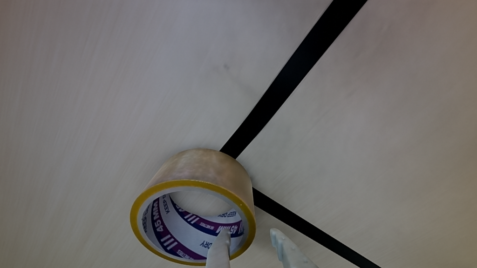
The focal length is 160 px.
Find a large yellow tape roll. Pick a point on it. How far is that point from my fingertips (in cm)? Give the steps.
Where the fingertips would meet: at (249, 231), depth ≈ 12.1 cm
Large yellow tape roll: at (209, 177), depth ≈ 10.7 cm
Forward = object depth - fingertip depth = 10.7 - 12.1 = -1.4 cm
Right of the fingertips ≈ -2.8 cm
Down from the fingertips ≈ -4.6 cm
Straight-line distance = sqrt(forward^2 + right^2 + down^2) = sqrt((-1.4)^2 + (-2.8)^2 + (-4.6)^2) = 5.6 cm
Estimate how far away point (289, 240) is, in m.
0.103
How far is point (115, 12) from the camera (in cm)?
10.2
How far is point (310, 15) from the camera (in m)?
0.102
